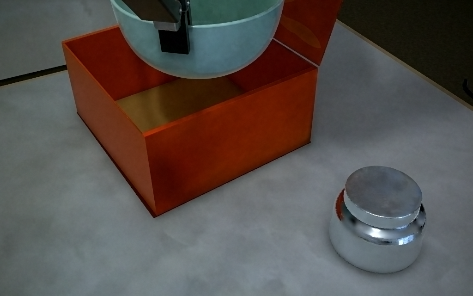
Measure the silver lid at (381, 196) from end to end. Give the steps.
Actual span: about 6.2 cm
Endpoints: (345, 187), (420, 206)
Span in the image = sqrt((420 - 345)^2 + (206 - 187)^2) = 77 px
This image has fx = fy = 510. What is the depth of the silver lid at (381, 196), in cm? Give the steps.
Distance = focal length * actual span / span in the image = 510 * 6.2 / 77 = 41.1 cm
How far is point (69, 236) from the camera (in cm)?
47.6
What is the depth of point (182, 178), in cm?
48.4
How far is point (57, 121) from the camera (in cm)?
61.6
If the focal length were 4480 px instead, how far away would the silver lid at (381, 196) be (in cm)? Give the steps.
Distance = focal length * actual span / span in the image = 4480 * 6.2 / 77 = 360.7 cm
